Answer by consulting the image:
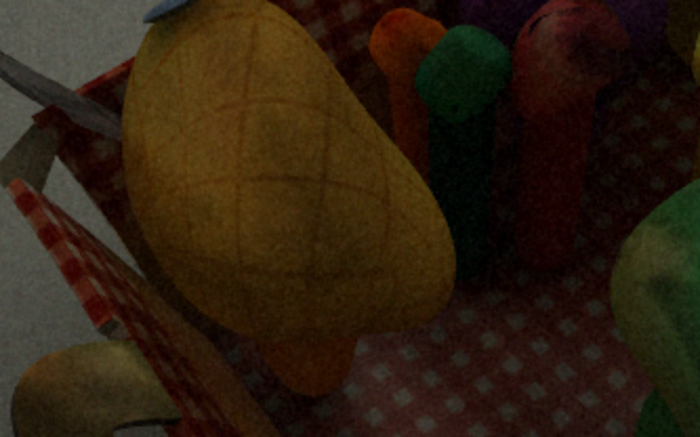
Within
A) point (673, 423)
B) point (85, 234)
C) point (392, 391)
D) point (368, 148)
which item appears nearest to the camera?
point (368, 148)

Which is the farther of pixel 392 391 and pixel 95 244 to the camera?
pixel 392 391

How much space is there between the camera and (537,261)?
0.431 m

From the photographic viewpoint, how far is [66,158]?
1.208 ft

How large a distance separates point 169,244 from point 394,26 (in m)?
0.096

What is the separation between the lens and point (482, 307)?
1.424ft

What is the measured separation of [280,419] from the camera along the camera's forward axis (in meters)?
0.417

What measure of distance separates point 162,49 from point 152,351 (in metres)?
0.074

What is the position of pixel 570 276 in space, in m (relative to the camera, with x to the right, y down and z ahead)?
(0.067, 0.018, 0.438)

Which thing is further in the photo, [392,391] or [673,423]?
[392,391]

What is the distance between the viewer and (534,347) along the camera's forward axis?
0.427 m

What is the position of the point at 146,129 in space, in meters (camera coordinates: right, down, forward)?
(-0.047, -0.021, 0.325)

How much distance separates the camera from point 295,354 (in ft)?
1.218

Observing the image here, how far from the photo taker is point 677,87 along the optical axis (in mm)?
468

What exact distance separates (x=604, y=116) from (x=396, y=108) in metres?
0.071

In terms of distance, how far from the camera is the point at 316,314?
30.5cm

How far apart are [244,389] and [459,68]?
0.123 m
